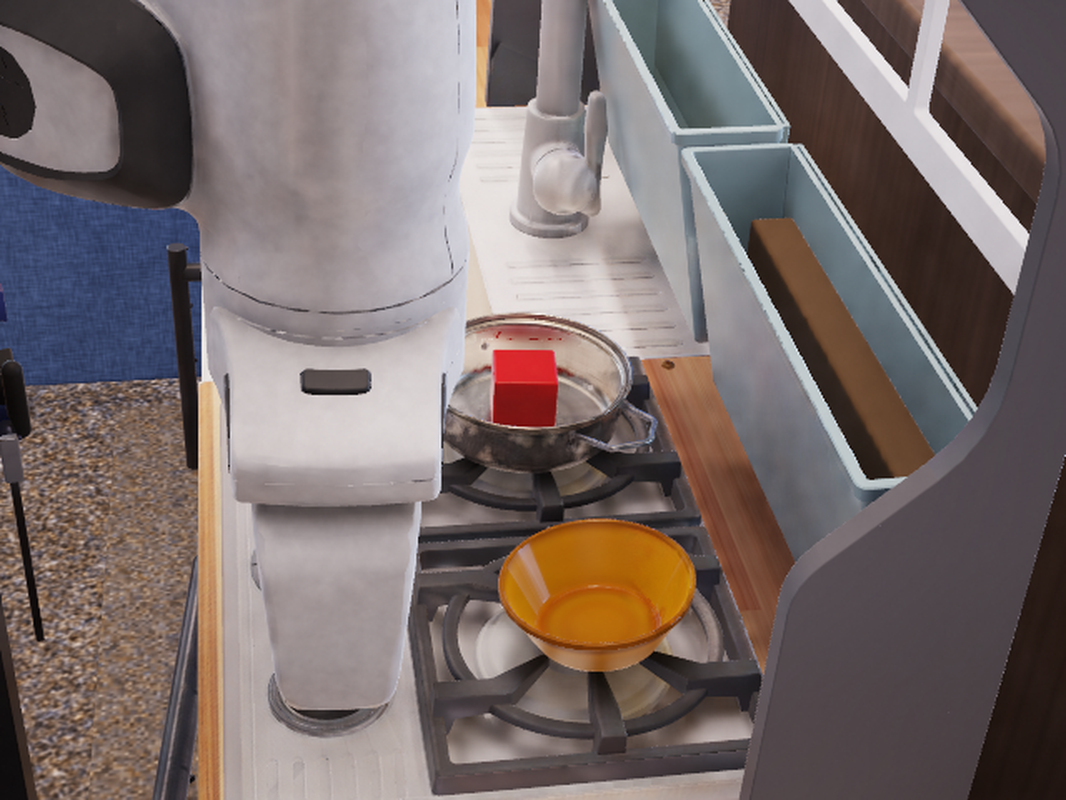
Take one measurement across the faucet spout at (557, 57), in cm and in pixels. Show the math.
Actual span ~ 2.5 cm
Edges: (539, 56), (582, 59)
Apparent span = sqrt((582 - 539)**2 + (59 - 56)**2) = 43 px
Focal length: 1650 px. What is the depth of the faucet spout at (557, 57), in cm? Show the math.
Depth = focal length * actual span / apparent span = 1650 * 2.5 / 43 = 95.9 cm
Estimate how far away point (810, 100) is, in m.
1.152
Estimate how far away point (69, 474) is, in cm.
164.5
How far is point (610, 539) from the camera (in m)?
0.689
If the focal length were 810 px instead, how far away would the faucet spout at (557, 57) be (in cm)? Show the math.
Depth = focal length * actual span / apparent span = 810 * 2.5 / 43 = 47.1 cm
